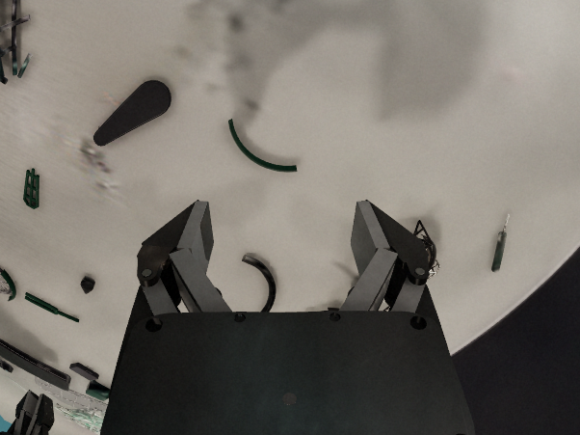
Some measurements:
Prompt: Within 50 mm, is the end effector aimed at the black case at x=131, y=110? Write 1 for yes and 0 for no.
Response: 0

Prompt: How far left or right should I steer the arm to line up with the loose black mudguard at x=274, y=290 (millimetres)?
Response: left: 5

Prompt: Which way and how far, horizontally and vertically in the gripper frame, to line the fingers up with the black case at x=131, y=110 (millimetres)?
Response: left: 92; up: 49

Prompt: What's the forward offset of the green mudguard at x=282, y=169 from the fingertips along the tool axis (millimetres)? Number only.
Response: 47

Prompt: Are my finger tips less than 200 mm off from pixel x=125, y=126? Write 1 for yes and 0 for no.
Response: 1

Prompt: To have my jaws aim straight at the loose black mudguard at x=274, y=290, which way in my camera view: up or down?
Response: down

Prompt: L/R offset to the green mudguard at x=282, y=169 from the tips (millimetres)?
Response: right: 1

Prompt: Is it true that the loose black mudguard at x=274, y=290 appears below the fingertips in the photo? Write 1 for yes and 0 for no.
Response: 1

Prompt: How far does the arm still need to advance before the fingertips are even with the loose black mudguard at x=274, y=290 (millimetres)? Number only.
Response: 52

